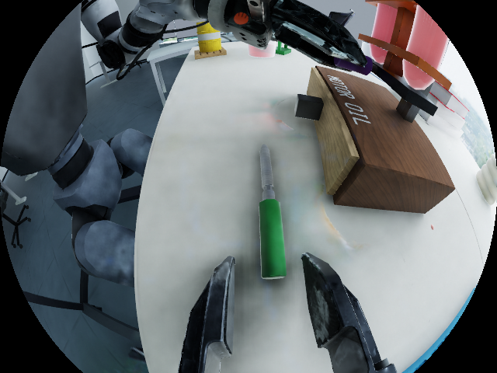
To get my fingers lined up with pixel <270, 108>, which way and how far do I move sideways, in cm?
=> 1.4 cm to the right
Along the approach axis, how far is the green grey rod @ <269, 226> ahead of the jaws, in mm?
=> 9 mm
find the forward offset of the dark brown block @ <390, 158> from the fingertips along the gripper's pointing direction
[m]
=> 0.012 m
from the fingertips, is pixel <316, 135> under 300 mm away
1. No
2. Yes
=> 2
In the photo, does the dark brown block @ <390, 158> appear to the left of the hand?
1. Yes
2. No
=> 2
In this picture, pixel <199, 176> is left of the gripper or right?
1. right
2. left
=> 2
